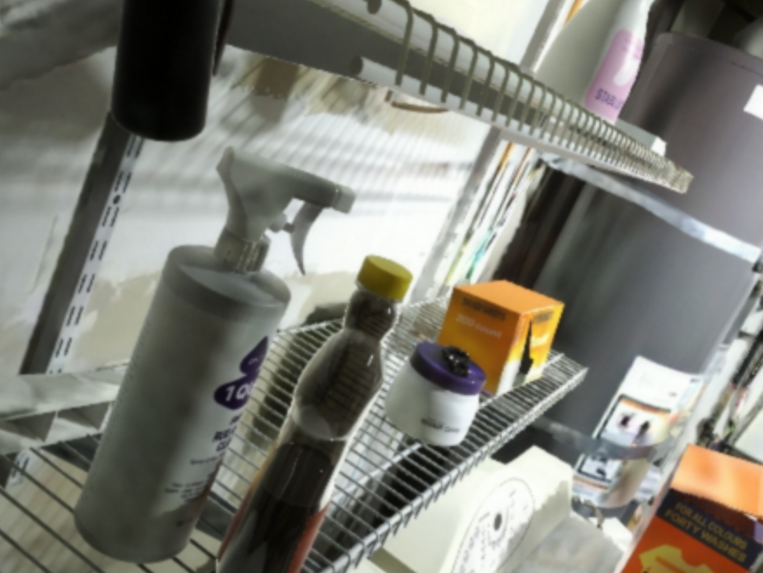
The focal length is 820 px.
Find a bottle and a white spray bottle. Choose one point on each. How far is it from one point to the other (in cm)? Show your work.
Bottle: at (276, 549), depth ≈ 53.9 cm
White spray bottle: at (178, 390), depth ≈ 50.2 cm
Gap across the image ≈ 12.1 cm
Depth gap = 53.9 − 50.2 = 3.7 cm
Total distance = √(gap across the image² + depth gap²) = √(12.1² + 3.7²) = 12.7 cm
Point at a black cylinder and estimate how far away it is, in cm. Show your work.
Position in the image: (161, 46)
Edge pixels: (118, 35), (224, 47)
Apparent size = √((224 − 118)² + (47 − 35)²) = 107 px
Real size ≈ 4.5 cm
Distance from the camera = focal length × real size / apparent size = 820 × 4.5 / 107 = 34.5 cm
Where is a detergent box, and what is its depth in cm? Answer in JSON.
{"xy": [708, 497], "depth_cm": 121.9}
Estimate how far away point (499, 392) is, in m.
1.111
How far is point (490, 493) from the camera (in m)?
1.255
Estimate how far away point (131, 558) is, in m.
0.537
